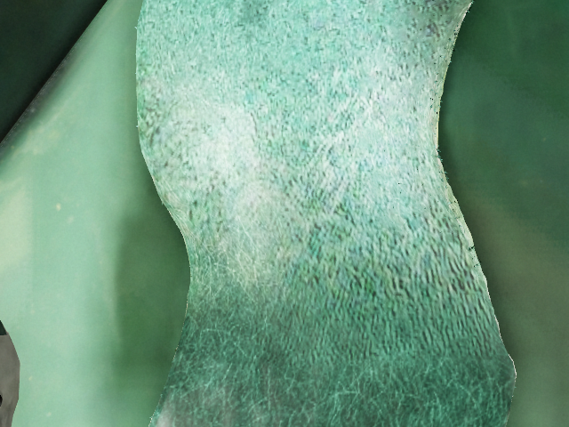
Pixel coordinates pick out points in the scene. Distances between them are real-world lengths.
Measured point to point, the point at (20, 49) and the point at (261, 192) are 5.9 centimetres apart.
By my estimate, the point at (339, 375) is 11.6 centimetres from the camera.
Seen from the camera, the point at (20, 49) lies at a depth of 12.8 centimetres.
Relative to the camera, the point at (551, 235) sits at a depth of 13.6 centimetres.
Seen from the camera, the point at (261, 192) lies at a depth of 12.2 centimetres.
